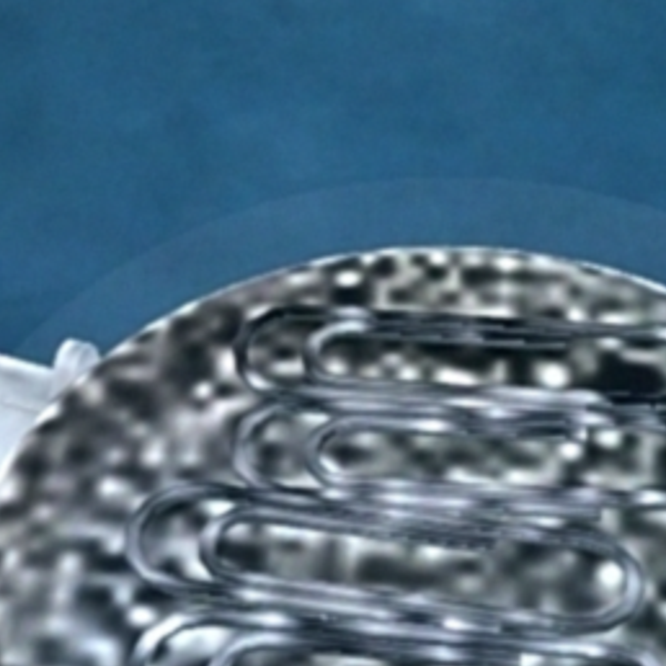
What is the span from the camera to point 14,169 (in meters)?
0.266

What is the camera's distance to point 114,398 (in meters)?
0.110

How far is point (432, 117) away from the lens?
0.888 feet

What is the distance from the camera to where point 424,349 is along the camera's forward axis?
0.365ft

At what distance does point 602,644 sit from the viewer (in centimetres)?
9.5

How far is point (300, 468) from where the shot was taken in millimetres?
105

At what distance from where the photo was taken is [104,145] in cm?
26.9

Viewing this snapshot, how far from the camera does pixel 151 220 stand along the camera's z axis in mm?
258

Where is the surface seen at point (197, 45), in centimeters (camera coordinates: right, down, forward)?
(-2.0, -4.4, 28.4)

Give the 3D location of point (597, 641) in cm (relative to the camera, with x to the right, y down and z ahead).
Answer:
(1.4, 1.6, 9.5)

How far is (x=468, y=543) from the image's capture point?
0.100 metres
